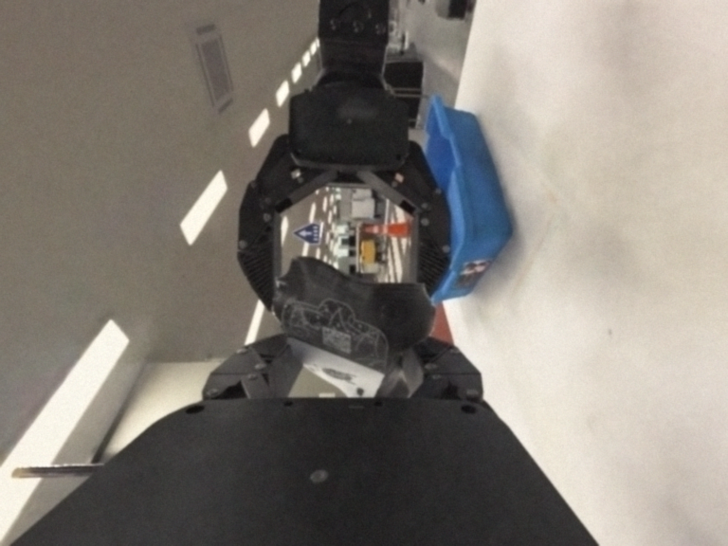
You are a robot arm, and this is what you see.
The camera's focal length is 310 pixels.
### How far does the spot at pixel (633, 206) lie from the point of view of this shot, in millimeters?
234 millimeters from the camera.

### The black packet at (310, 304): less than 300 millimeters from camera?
yes

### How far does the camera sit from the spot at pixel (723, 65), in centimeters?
Somewhere near 17.7 centimeters.

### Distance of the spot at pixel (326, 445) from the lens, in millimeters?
The spot at pixel (326, 445) sits about 61 millimeters away.

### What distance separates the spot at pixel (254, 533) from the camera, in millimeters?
About 42 millimeters.

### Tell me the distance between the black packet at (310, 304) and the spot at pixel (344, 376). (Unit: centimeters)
~6.3 centimeters

